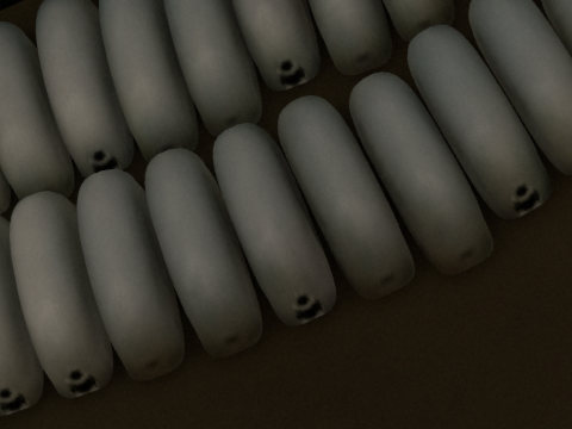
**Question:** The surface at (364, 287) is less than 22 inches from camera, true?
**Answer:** No

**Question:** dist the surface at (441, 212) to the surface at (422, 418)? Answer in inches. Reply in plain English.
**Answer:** Roughly 3.2 inches in a straight line.

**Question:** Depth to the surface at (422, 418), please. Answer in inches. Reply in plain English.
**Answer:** Looks like 34.1 inches.

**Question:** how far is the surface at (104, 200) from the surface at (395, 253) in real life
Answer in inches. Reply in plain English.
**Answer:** About 4.9 inches apart.

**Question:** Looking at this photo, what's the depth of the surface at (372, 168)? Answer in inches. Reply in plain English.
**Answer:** Looks like 36.7 inches.

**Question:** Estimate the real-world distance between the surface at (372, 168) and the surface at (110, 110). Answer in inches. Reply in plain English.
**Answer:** It comes to 4.6 inches.

